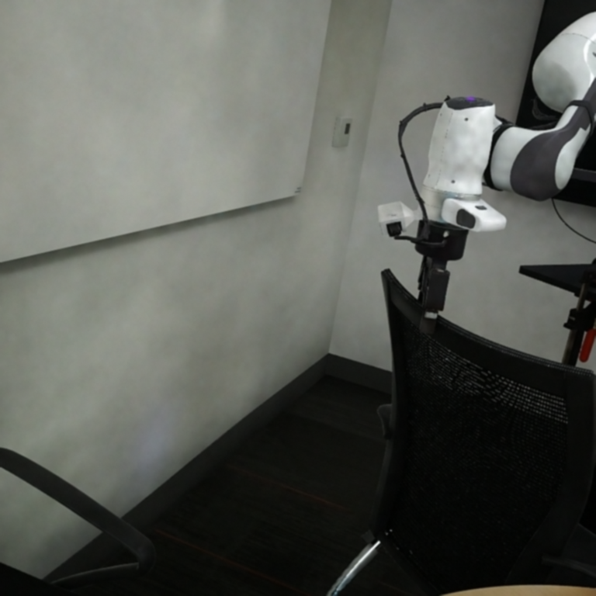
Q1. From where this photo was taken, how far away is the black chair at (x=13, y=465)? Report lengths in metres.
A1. 1.12

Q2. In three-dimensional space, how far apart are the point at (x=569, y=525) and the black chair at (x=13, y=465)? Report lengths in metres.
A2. 0.81

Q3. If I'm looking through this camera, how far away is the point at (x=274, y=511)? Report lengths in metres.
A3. 2.24

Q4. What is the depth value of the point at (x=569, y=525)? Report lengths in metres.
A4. 1.07

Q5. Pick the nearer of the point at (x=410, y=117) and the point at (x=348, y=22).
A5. point at (x=410, y=117)

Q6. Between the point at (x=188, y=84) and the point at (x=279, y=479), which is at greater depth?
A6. point at (x=279, y=479)

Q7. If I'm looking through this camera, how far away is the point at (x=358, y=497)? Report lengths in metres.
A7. 2.38

